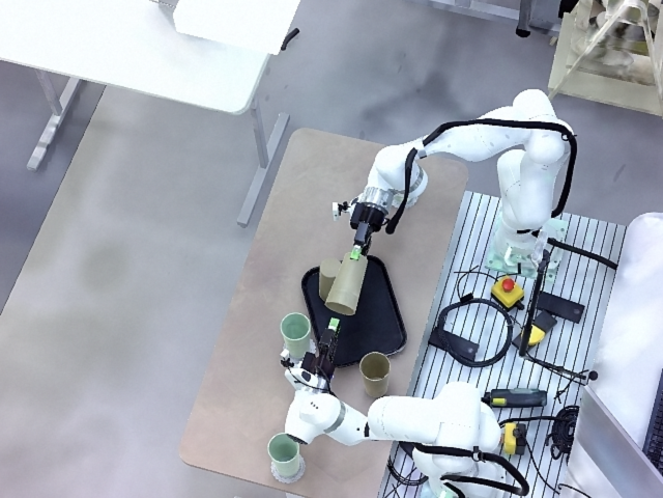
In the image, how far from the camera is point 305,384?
11.524ft

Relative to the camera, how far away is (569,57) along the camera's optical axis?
16.469ft

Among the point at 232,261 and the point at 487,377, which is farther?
the point at 232,261

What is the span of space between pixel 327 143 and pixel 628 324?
1120mm

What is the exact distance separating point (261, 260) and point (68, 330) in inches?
48.88

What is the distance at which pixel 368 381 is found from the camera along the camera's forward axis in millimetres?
3744

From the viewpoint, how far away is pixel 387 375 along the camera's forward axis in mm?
3736

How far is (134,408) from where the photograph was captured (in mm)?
4860

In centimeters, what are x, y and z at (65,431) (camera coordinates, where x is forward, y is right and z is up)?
(483.1, -97.9, -67.0)

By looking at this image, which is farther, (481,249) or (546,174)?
(481,249)

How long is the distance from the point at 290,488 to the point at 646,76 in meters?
2.22

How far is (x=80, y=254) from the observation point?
203.75 inches

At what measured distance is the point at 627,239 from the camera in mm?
4166

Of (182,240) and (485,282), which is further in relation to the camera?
(182,240)

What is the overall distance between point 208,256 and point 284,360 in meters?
1.64

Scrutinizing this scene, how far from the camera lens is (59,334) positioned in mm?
5016

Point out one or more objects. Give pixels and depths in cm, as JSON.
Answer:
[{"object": "beige cup", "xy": [349, 295], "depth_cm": 362.3}, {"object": "green cup", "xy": [298, 344], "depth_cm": 383.1}, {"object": "stand", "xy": [644, 79], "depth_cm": 495.1}, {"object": "monitor", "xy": [624, 451], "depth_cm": 347.4}]

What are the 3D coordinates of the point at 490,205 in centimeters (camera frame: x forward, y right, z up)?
(433.0, 52.5, 14.2)
